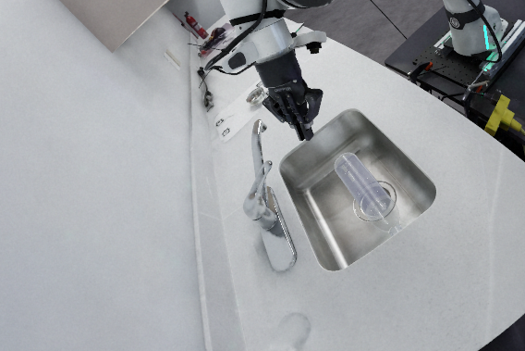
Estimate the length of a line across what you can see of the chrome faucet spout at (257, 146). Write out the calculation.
Real size ~ 12.5 cm
Endpoints: (255, 172), (260, 119)
Apparent size = sqrt((260 - 255)**2 + (172 - 119)**2) = 53 px
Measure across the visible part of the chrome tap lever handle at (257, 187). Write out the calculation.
Real size ~ 11.1 cm
Endpoints: (252, 220), (260, 169)
Apparent size = sqrt((260 - 252)**2 + (220 - 169)**2) = 52 px
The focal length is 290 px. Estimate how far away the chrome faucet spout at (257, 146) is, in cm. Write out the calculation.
Depth = focal length * real size / apparent size = 290 * 12.5 / 53 = 68.4 cm
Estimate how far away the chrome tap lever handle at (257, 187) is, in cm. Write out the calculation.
Depth = focal length * real size / apparent size = 290 * 11.1 / 52 = 61.9 cm
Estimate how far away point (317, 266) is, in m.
0.51
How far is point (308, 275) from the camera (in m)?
0.51
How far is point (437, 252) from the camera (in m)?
0.38
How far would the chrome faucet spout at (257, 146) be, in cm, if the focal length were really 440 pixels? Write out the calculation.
Depth = focal length * real size / apparent size = 440 * 12.5 / 53 = 103.8 cm
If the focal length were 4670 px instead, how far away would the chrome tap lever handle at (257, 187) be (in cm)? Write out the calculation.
Depth = focal length * real size / apparent size = 4670 * 11.1 / 52 = 996.9 cm
